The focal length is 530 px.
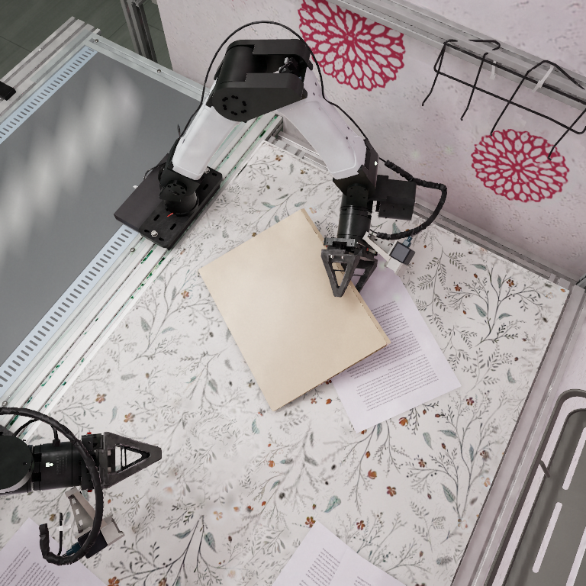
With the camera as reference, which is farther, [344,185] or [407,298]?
[407,298]

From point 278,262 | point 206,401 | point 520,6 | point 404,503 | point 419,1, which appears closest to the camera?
point 520,6

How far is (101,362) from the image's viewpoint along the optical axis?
3.113 feet

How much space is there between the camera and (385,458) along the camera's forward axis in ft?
2.929

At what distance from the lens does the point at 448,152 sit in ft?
3.317

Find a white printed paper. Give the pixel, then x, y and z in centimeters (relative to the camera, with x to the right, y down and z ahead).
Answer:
(313, 565), at (3.3, 42.2, 82.2)

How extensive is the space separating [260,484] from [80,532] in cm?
29.9

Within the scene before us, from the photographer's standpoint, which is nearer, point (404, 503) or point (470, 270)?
point (404, 503)

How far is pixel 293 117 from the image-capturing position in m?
0.753

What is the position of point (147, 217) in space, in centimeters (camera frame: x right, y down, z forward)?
(-28.9, -14.9, 105.2)

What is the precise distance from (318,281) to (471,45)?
17.68 inches

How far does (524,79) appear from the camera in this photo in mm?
768

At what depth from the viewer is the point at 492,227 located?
43.88 inches

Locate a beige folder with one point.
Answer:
(332, 336)

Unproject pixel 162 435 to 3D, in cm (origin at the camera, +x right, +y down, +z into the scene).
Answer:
(-22.1, 24.2, 90.0)

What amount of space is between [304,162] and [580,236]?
1.852 feet

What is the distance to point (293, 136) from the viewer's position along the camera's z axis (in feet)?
4.033

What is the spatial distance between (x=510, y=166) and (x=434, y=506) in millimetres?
605

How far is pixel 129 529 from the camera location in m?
0.839
